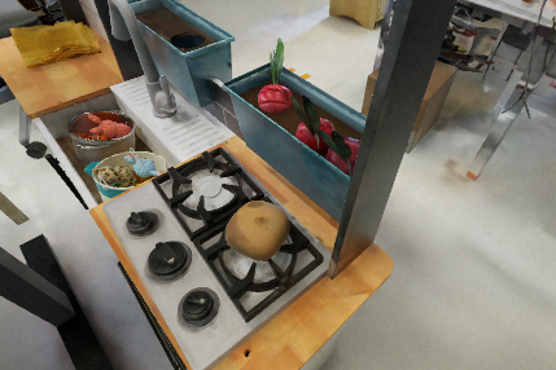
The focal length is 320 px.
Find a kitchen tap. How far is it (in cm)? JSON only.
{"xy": [125, 30], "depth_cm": 61.4}
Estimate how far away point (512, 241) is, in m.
1.193
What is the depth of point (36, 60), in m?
0.769
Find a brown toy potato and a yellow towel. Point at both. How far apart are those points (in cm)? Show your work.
Brown toy potato: at (267, 228), depth ≈ 40.1 cm
Yellow towel: at (68, 38), depth ≈ 80.6 cm
Offset in the image plane ≈ 69.5 cm
Depth offset = 80.6 - 40.1 = 40.5 cm
Distance = √(offset in the image plane² + depth offset²) = √(69.5² + 40.5²) = 80.4 cm
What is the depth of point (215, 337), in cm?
38.1
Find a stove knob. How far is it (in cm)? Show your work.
Pixel: (173, 260)
Edge pixels: (149, 258), (187, 258)
Apparent size = 187 - 149 = 38 px
True size ≈ 5.0 cm
Depth = focal length · true size / apparent size = 320 · 5.0 / 38 = 42.1 cm
